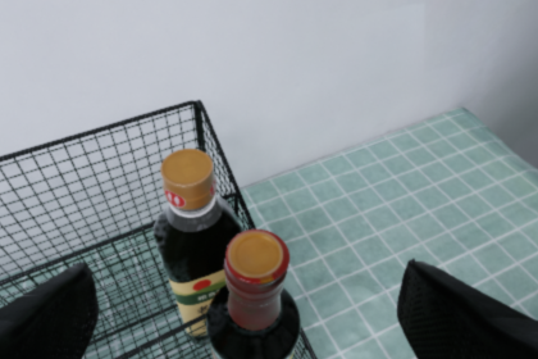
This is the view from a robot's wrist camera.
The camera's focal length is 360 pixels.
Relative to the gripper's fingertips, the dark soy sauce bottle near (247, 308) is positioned 0.2 cm right, 5.4 cm down and 6.0 cm forward.
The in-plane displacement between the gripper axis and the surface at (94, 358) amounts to 16.9 cm left and 25.1 cm down.
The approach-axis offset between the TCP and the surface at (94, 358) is 22.7 cm.
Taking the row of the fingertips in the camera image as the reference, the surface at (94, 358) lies below it.
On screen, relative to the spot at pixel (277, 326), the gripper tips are higher.
